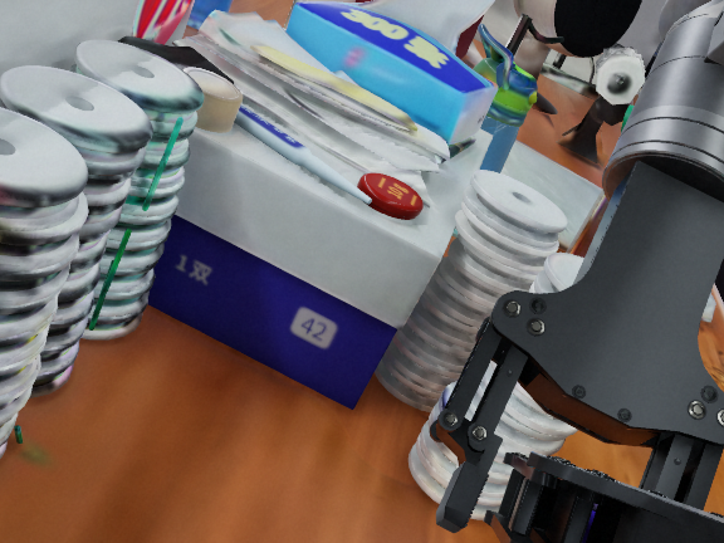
I need the actual distance from the point at (720,84) to the papers seen at (254,49), not the on-screen one.
A. 34.3 centimeters
B. 22.1 centimeters

A. 34.3 centimeters

I need the actual distance from the point at (531,213) to the point at (317,96), not the on-screen one.
A. 39.3 centimeters
B. 10.0 centimeters
C. 15.8 centimeters
D. 24.9 centimeters

C. 15.8 centimeters

I need the actual distance from the point at (474,120) to the point at (498,471), not the on-screen one.
A. 61.9 centimeters
B. 126.3 centimeters
C. 30.4 centimeters
D. 257.5 centimeters

C. 30.4 centimeters

I need the actual distance from the point at (593,245) to the point at (479,14), not the on-screen one.
A. 23.4 centimeters
B. 42.6 centimeters
C. 77.5 centimeters

B. 42.6 centimeters

Tell me the distance between the camera and the point at (720,84).
A. 64.3 centimeters
B. 33.1 centimeters

B. 33.1 centimeters

Which one's further back, the point at (474,120) or the papers seen at (254,49)?
A. the papers seen at (254,49)
B. the point at (474,120)

B. the point at (474,120)

How far away from the viewer does the point at (593,245) sit?
A. 64.2 centimeters
B. 32.8 centimeters
C. 125.6 centimeters

B. 32.8 centimeters

How much more depth does the point at (479,14) have than the point at (498,471)?
A. 40.4 centimeters
B. 58.2 centimeters
C. 19.5 centimeters
D. 28.1 centimeters

C. 19.5 centimeters

